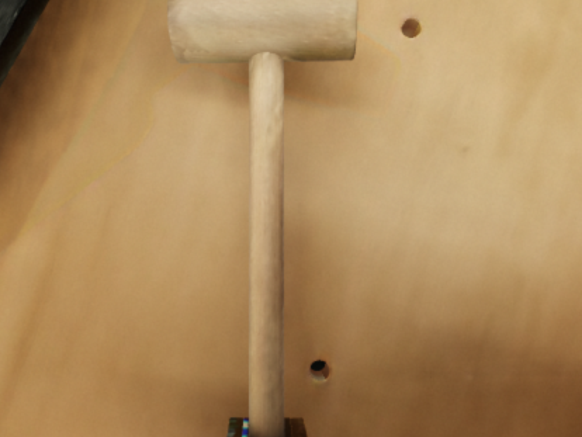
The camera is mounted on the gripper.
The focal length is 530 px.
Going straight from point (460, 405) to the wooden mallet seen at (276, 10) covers 18.5 centimeters.
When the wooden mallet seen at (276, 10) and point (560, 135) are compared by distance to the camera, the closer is the wooden mallet seen at (276, 10).
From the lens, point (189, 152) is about 24.0 centimeters away.
